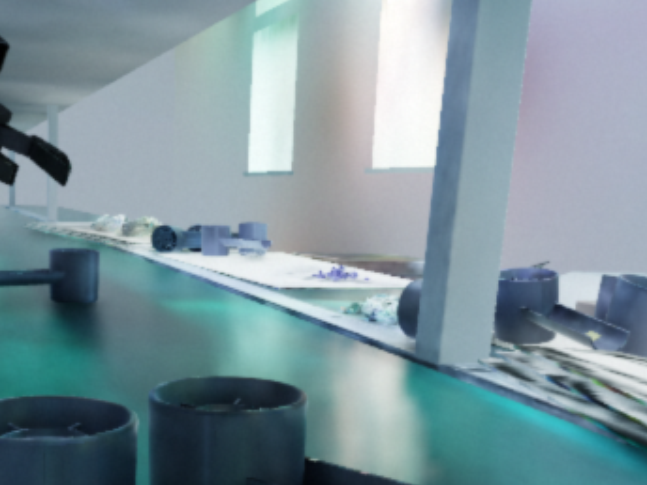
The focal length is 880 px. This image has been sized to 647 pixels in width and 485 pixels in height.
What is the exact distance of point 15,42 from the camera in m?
1.912

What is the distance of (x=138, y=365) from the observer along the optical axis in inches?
27.07

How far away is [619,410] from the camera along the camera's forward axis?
0.548 m

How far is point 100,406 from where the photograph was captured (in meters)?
0.306

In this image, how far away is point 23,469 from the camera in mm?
251

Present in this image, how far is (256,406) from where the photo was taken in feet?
1.163

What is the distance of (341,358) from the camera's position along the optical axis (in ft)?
2.531

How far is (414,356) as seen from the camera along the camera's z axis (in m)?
0.764
